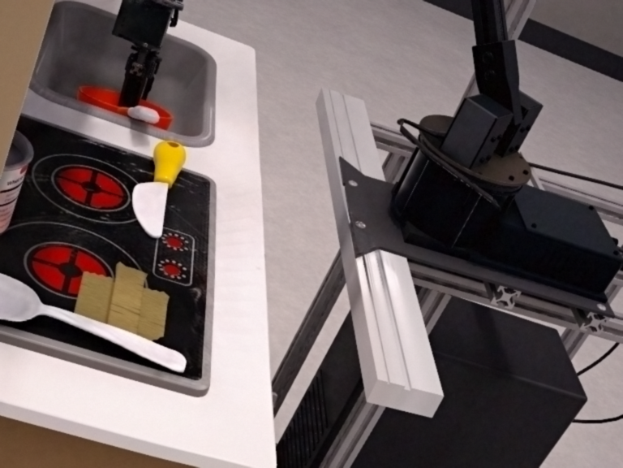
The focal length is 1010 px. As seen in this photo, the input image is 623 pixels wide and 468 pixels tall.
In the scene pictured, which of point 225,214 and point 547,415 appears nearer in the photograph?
point 225,214

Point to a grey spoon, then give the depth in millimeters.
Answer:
(27, 306), 614 millimeters

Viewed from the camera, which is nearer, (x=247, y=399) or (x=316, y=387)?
(x=247, y=399)

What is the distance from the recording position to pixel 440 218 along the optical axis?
0.826 m

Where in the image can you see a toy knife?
(168,152)

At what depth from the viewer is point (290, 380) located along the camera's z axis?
1.251m

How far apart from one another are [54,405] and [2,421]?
3.8cm

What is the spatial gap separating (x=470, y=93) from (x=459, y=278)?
25.0 centimetres

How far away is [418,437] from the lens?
112.5 centimetres

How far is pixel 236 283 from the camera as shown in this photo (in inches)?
29.73

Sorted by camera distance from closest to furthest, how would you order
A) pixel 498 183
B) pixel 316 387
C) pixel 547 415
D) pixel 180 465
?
pixel 180 465
pixel 498 183
pixel 547 415
pixel 316 387

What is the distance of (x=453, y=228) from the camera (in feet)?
2.708

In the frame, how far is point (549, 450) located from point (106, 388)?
688 mm

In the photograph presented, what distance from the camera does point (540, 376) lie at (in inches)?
43.68

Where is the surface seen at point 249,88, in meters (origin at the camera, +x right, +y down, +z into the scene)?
(-0.066, -0.154, 1.076)

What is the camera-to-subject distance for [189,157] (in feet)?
2.925

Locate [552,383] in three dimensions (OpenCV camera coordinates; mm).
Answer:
(264, 164, 1107)

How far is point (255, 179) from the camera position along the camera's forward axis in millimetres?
908

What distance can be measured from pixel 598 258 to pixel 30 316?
0.477 meters
